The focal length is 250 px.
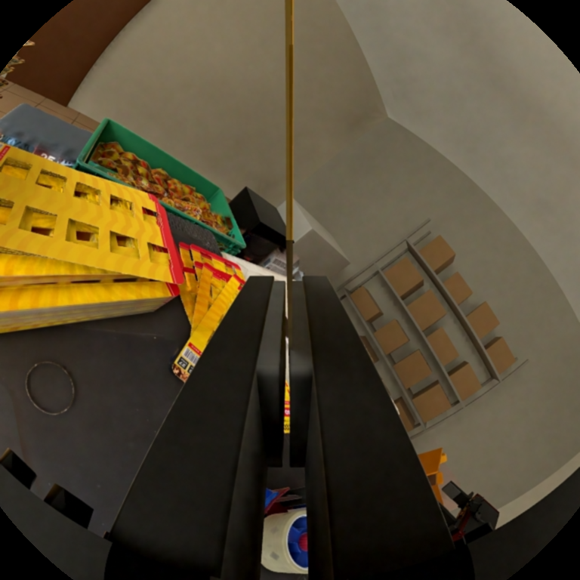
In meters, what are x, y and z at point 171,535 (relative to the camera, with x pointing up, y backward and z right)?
(-0.017, -0.010, -0.008)

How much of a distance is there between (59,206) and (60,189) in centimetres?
4.9

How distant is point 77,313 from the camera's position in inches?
7.63

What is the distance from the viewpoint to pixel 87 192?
0.235 m

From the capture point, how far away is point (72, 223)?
7.51 inches

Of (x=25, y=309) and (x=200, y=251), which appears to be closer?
(x=25, y=309)

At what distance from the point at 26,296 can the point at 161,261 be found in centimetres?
17.7

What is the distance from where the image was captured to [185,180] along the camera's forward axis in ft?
2.916

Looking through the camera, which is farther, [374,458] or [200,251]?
[200,251]

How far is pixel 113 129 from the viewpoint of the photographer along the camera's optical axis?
57.1 cm

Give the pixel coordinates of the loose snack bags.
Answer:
[112, 152]

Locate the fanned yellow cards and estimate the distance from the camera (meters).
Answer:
(201, 311), 0.405 meters

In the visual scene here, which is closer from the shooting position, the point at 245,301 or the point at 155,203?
the point at 245,301

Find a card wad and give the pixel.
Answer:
(107, 308)

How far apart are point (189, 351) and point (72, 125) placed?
1171 millimetres

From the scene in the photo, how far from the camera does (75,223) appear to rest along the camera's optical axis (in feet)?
0.654

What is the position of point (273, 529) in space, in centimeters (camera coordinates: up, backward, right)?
(-27.8, -19.5, -1.9)

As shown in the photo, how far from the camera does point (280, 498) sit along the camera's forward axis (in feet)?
0.780

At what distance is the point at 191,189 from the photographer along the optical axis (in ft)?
2.900

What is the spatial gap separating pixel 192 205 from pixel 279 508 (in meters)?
0.896
